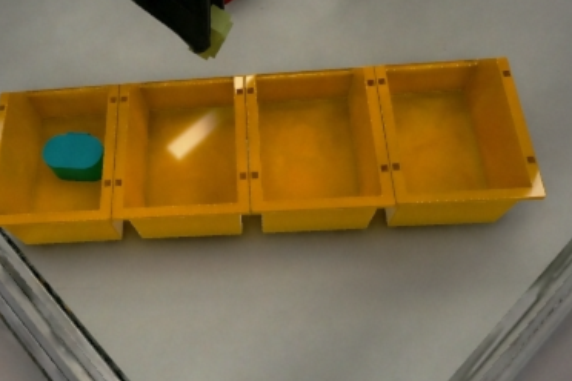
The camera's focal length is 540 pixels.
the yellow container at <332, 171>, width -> 0.119 m
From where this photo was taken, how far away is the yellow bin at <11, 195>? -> 0.526 m
